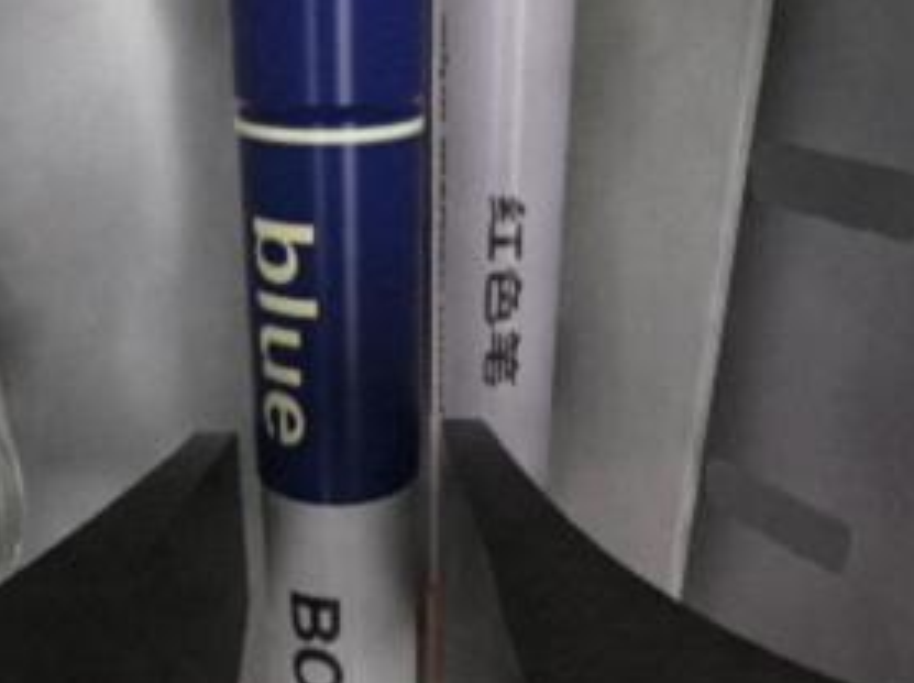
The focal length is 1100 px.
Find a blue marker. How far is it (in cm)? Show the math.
Pixel: (341, 565)
Edge pixels: (264, 559), (415, 559)
Size in the image = 415 - 264 = 151 px
Actual size ≈ 1.5 cm
Depth = focal length × actual size / size in the image = 1100 × 1.5 / 151 = 10.9 cm
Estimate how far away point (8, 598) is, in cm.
6.9
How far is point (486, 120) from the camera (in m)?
0.118
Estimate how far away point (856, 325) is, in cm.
11.7
